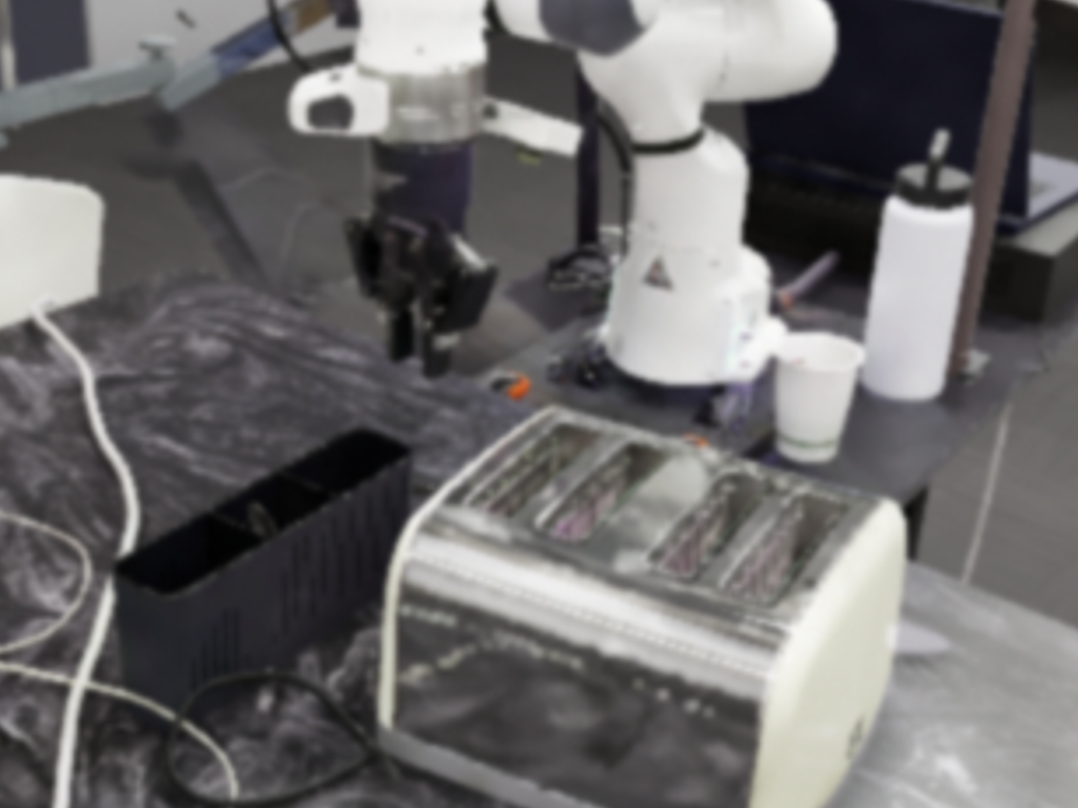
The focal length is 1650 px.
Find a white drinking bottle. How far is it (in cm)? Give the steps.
Position in the image: (915, 327)
Edge pixels: (897, 398), (941, 133)
Apparent size = √((941 - 897)² + (398 - 133)²) = 269 px
Actual size ≈ 28.2 cm
Distance = focal length · actual size / apparent size = 1650 · 28.2 / 269 = 173.0 cm
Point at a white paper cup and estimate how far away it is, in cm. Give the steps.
Position in the image: (817, 410)
Edge pixels: (819, 332), (819, 461)
Apparent size = 461 - 332 = 129 px
Actual size ≈ 13.2 cm
Distance = focal length · actual size / apparent size = 1650 · 13.2 / 129 = 168.8 cm
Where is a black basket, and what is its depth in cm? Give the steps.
Position in the image: (341, 512)
Edge pixels: (223, 500), (307, 645)
Apparent size = √((307 - 223)² + (645 - 500)²) = 168 px
Actual size ≈ 12.0 cm
Distance = focal length · actual size / apparent size = 1650 · 12.0 / 168 = 117.9 cm
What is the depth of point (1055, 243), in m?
1.972
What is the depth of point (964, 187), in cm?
167.7
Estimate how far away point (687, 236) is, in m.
1.626
